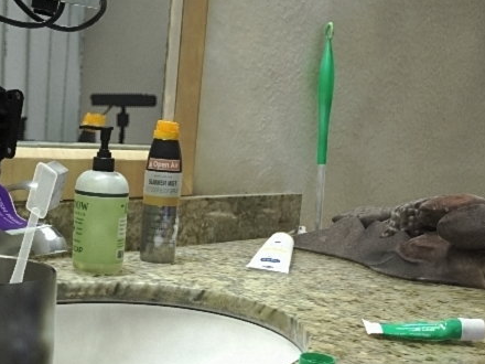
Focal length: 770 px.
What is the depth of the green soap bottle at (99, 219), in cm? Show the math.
True size ≈ 12.6 cm
Edges: (95, 273), (103, 172)
Size in the image = √((103 - 95)² + (273 - 172)²) = 101 px
Distance = focal length × true size / size in the image = 770 × 12.6 / 101 = 96.1 cm
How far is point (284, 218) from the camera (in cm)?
140.2
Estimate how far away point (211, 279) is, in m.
0.987
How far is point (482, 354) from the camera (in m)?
0.738
